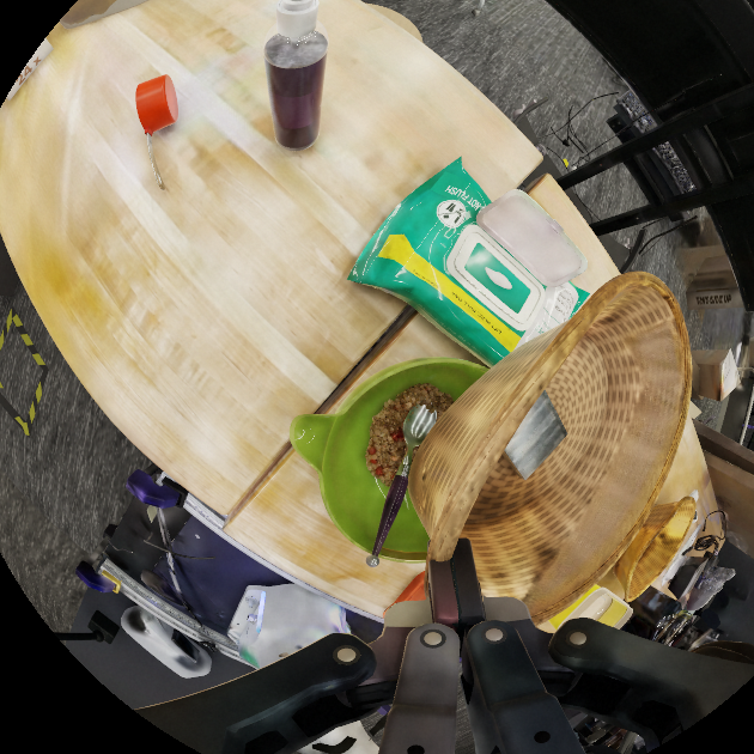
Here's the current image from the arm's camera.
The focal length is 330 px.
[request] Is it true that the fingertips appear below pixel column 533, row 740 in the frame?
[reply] No.
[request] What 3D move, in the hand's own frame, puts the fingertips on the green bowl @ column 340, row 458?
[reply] Left by 85 mm; down by 44 mm; forward by 185 mm.
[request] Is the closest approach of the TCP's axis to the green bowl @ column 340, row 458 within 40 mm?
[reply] No.
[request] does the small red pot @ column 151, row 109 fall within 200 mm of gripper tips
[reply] No.
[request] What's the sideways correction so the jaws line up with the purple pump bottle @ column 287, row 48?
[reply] Left by 98 mm.
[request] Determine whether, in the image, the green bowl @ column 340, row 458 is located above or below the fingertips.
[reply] Above.
